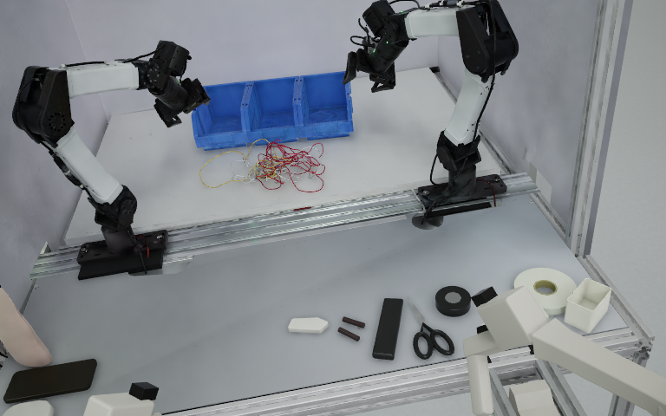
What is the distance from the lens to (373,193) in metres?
1.544

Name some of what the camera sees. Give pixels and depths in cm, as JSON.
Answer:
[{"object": "black rectangular block", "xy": [388, 339], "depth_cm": 108.5}, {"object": "cream-white box", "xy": [584, 310], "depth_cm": 104.8}, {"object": "black phone", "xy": [69, 381], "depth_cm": 108.9}, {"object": "blue bin", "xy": [333, 113], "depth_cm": 190.5}]

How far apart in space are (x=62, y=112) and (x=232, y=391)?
0.604 metres

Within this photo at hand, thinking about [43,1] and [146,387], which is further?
[43,1]

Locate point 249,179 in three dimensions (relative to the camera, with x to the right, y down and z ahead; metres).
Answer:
(-0.224, -0.075, 1.636)

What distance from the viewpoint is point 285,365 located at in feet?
3.544

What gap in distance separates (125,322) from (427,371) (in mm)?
601

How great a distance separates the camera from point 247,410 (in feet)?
3.313

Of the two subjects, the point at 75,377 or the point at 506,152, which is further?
the point at 506,152

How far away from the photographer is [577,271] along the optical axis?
1.196 m

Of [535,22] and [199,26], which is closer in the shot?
[535,22]

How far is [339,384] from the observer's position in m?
1.033

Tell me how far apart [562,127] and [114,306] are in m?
1.010

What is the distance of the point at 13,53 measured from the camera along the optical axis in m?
1.413

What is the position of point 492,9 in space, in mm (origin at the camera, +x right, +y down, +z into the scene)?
(309, -382, 1180)

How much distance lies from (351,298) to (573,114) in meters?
0.585

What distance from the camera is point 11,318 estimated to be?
1.051m

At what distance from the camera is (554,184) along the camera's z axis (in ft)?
4.560
